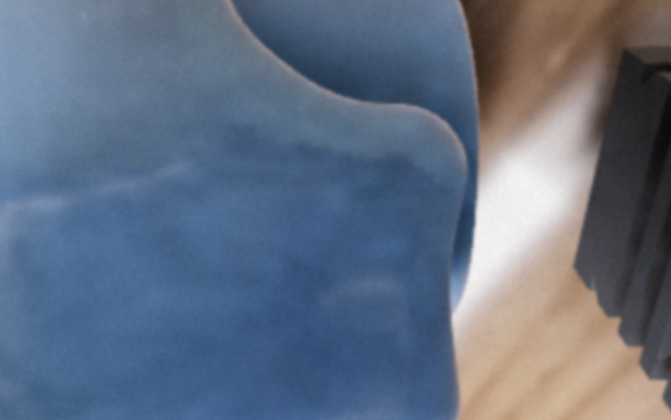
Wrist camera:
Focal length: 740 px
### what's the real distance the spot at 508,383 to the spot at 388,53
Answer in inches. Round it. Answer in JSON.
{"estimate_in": 2}

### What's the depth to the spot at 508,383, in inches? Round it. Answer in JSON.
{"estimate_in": 4}

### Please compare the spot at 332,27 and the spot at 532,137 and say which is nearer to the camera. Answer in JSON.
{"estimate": "spot at 332,27"}

